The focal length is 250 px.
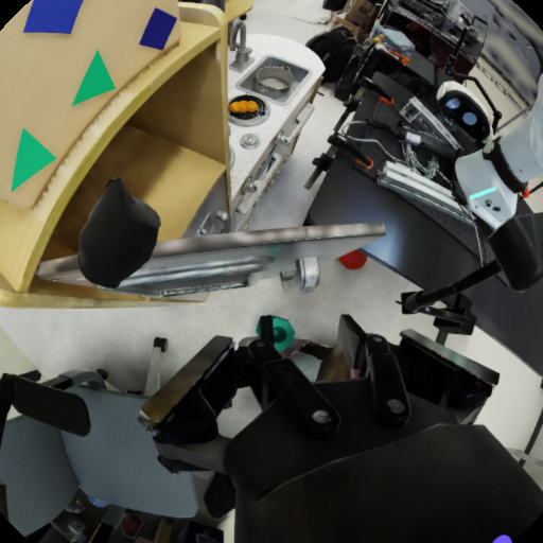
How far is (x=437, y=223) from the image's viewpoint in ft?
1.583

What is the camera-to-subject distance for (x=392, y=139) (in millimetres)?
494

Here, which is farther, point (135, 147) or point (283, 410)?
point (135, 147)

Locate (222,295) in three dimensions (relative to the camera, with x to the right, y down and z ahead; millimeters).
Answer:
(-221, 107, 1102)

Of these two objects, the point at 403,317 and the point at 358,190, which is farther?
the point at 403,317

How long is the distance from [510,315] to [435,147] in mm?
550

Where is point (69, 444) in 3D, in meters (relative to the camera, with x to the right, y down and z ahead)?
(-0.666, 0.572, 0.486)

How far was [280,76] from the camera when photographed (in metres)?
0.707

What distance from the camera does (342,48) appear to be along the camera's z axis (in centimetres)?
105.9

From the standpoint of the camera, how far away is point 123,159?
37.2 centimetres

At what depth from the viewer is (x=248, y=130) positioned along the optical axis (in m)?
0.610

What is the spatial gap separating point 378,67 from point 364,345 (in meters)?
1.854

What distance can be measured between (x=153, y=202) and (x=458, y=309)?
651 mm

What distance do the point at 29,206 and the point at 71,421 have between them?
45.4cm

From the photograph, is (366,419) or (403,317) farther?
(403,317)

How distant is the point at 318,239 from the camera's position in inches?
5.60

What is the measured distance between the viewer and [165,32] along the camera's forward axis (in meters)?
0.109
